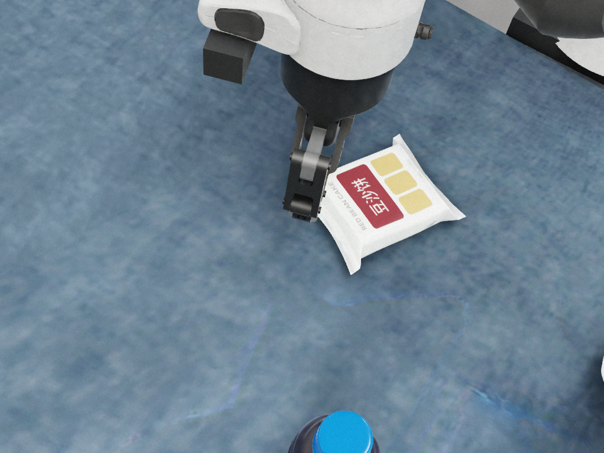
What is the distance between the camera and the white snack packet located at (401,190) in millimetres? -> 718 millimeters
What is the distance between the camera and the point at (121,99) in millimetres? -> 773 millimeters
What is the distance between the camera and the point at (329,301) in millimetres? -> 695 millimeters
